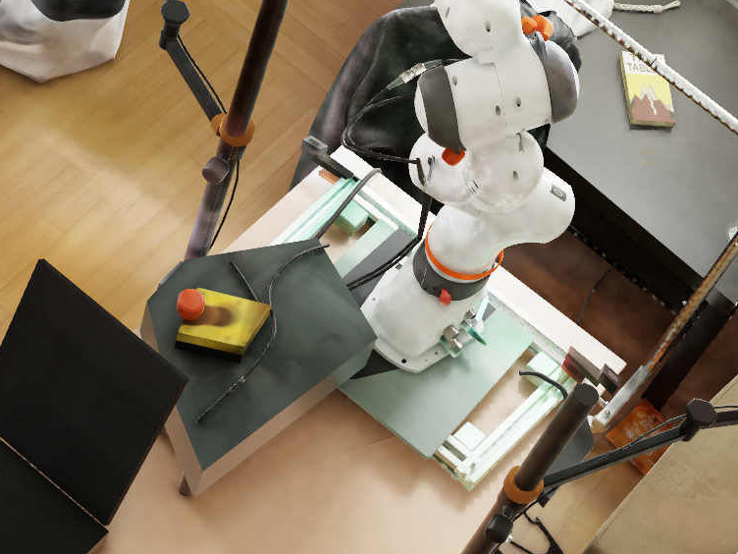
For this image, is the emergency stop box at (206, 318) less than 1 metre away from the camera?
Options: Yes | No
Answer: No
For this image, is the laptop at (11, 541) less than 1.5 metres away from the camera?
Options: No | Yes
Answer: No
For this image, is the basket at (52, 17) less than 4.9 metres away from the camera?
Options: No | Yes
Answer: Yes
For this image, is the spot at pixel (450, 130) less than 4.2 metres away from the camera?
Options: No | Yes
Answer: Yes
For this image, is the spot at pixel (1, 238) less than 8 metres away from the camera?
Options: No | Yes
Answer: Yes
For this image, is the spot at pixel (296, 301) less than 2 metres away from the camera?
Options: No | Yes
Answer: No
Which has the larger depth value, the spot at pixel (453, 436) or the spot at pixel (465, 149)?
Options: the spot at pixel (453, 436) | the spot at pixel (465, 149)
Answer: the spot at pixel (453, 436)
